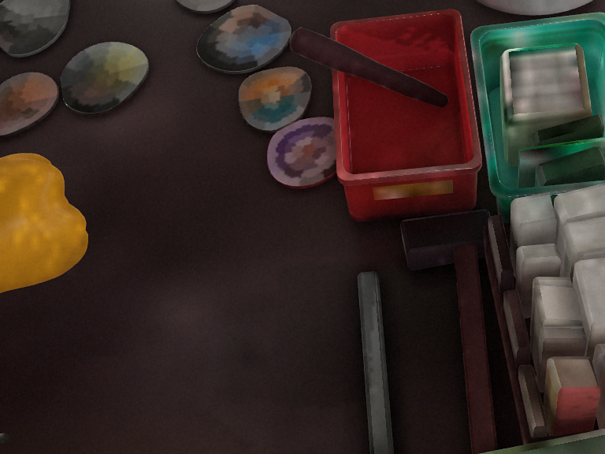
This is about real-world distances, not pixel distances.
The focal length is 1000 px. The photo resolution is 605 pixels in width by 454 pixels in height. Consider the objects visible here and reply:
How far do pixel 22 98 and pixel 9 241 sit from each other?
1.230 ft

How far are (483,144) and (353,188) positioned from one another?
0.386 ft

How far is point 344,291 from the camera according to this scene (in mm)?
674

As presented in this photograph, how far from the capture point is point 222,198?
2.407ft

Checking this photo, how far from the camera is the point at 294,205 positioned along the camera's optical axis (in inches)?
28.33

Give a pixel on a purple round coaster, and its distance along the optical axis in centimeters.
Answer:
(292, 161), 73.6 centimeters

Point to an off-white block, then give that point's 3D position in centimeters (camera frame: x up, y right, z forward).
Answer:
(551,303), at (-4.3, 13.9, 55.7)

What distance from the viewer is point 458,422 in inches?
24.07

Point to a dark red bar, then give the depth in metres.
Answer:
(478, 385), 0.598 metres

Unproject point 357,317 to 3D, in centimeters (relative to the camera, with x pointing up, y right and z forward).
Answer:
(-6.0, 3.6, 66.2)

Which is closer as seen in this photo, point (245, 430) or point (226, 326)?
point (245, 430)

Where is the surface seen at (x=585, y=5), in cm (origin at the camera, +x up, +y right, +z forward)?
(17.2, 22.0, 77.7)

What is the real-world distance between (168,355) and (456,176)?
22.6 centimetres

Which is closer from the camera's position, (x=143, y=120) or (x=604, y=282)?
(x=604, y=282)

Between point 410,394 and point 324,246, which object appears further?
point 324,246

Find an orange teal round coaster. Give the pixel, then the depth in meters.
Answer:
[277,98], 0.772 meters

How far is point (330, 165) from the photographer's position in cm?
72.9

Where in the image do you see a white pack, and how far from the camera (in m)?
(560, 94), 0.660 m

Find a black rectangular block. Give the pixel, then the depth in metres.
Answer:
(422, 250), 0.653 metres

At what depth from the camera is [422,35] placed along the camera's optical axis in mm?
737

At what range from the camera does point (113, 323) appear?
0.69 meters

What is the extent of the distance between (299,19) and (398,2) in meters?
0.08

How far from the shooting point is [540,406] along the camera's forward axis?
21.95 inches
